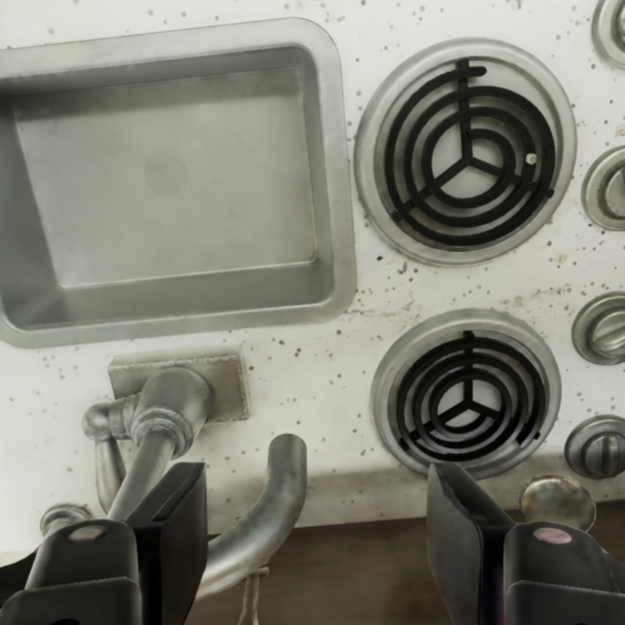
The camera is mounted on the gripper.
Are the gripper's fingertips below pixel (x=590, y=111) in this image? Yes.
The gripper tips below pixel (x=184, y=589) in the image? No.
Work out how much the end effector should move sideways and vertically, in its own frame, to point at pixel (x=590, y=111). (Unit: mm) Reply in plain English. Aligning the claw with pixel (x=590, y=111) in the gripper's own frame takes 167mm to the right and 157mm up.
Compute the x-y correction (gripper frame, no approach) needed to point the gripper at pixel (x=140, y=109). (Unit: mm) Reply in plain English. In the gripper's own frame, pointing the fingers straight at pixel (x=140, y=109) calls for a shift of 124mm to the left and 179mm up.
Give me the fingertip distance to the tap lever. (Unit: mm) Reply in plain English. Straight-line range from the fingertips to the tap lever: 280mm.
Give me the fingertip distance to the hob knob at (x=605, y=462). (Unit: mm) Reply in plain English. Straight-line range from the fingertips to the hob knob at (x=605, y=462): 359mm.
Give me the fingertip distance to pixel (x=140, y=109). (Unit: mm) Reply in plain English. Straight-line range from the fingertips to pixel (x=140, y=109): 356mm.
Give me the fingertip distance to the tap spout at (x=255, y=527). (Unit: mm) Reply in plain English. Straight-line range from the fingertips to the tap spout at (x=255, y=527): 114mm.
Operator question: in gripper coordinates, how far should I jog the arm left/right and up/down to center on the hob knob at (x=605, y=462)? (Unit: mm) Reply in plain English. In gripper coordinates, pointing the fingers straight at the hob knob at (x=605, y=462) calls for a shift of 210mm to the right and 74mm down.
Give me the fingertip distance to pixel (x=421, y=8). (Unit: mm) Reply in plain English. Straight-line range from the fingertips to pixel (x=421, y=8): 298mm.
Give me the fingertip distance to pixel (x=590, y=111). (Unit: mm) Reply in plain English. Straight-line range from the fingertips to pixel (x=590, y=111): 319mm.
